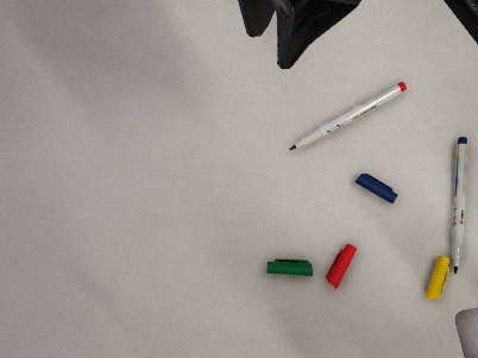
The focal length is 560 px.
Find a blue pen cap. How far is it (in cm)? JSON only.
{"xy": [377, 188], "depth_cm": 53.0}
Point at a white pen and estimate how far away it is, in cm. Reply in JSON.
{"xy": [369, 106], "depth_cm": 55.1}
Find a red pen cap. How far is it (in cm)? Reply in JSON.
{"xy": [337, 277], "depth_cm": 50.4}
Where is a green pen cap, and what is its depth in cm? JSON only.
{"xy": [277, 267], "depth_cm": 50.2}
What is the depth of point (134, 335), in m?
0.486
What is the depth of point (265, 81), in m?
0.558
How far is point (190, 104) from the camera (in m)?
0.544
